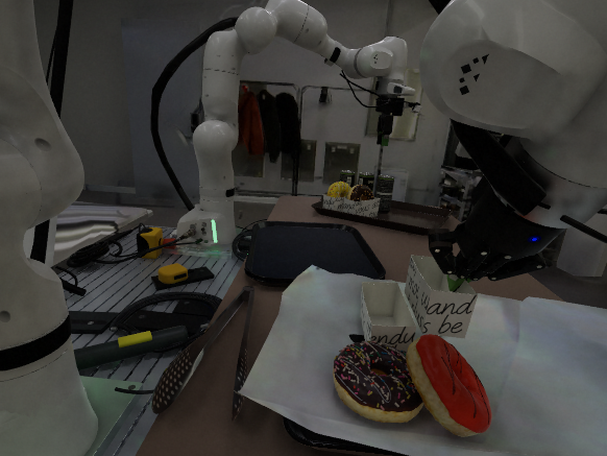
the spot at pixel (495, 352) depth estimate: 488 millimeters.
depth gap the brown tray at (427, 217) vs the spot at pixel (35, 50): 838 millimeters.
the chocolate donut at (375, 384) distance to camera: 341 millimeters.
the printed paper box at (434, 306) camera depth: 406 millimeters.
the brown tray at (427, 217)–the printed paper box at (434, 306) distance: 816 millimeters.
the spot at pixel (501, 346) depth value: 500 millimeters.
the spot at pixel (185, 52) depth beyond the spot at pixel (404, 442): 743 millimeters.
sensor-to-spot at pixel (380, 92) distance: 1238 millimeters.
